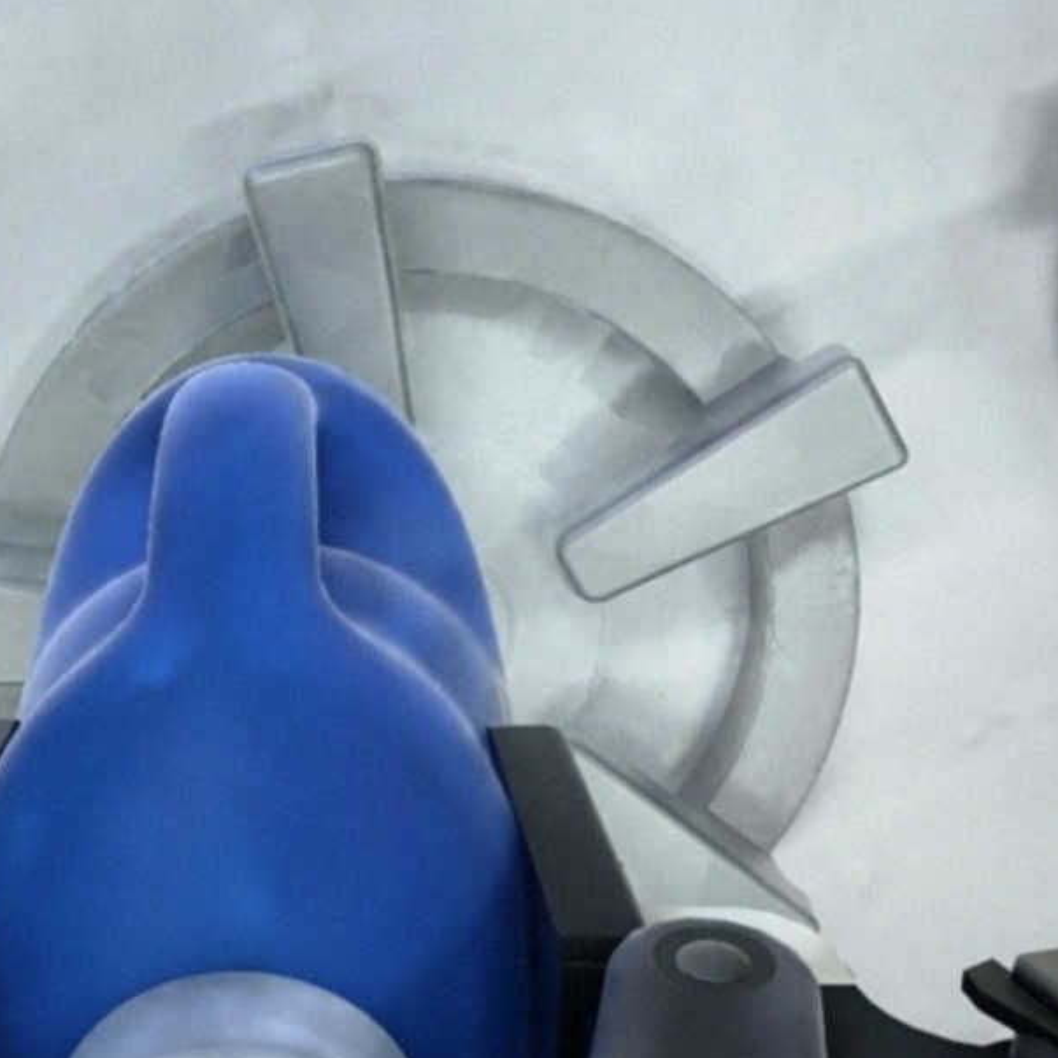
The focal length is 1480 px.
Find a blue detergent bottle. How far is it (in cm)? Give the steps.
Pixel: (302, 730)
Edge pixels: (0, 758), (491, 758)
Size in the image = 491 - 0 = 491 px
Physical size ~ 3.5 cm
Depth = focal length * physical size / size in the image = 1480 * 3.5 / 491 = 10.5 cm
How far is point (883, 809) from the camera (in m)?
0.24
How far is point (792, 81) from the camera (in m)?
0.21
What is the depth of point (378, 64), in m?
0.21
